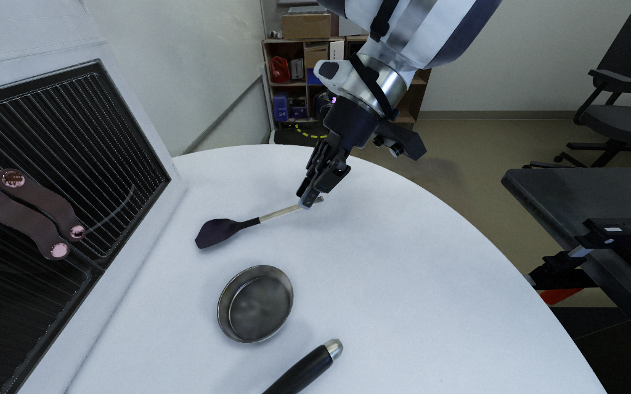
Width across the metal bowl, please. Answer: About 91mm
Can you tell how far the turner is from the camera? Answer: About 370mm
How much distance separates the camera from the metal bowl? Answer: About 294mm
